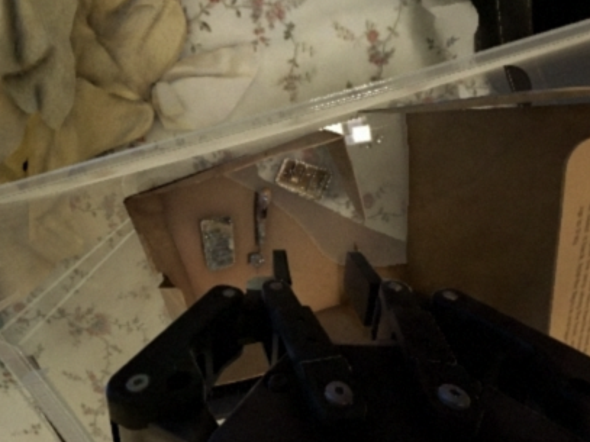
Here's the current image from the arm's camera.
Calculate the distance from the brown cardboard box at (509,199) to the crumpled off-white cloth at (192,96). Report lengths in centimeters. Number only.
37.8
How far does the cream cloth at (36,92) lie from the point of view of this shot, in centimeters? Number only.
28.2
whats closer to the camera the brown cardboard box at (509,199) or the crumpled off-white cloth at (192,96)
brown cardboard box
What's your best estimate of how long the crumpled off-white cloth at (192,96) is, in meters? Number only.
0.137
